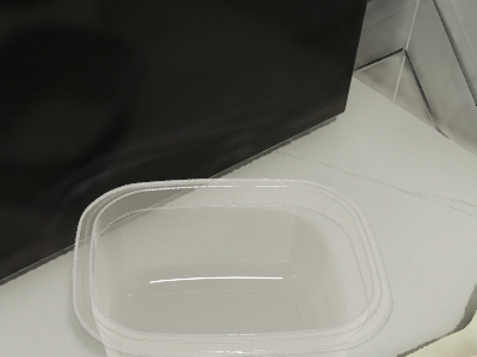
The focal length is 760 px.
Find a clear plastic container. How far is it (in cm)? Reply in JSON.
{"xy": [254, 257], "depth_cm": 44.9}
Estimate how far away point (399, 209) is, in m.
0.501
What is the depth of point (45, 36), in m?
0.356
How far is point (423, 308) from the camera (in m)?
0.440
